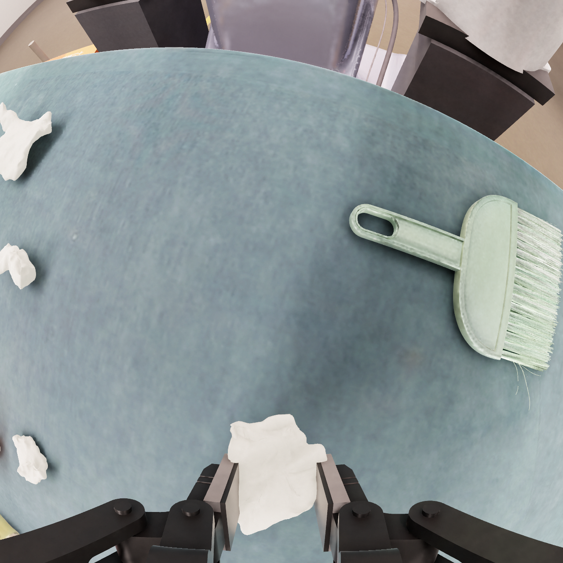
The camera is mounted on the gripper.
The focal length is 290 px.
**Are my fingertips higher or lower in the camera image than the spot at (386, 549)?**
higher

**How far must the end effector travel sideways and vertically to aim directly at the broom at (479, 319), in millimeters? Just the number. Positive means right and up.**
[129, 61]

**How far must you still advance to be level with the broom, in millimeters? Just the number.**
53

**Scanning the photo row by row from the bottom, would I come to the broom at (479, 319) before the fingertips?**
no

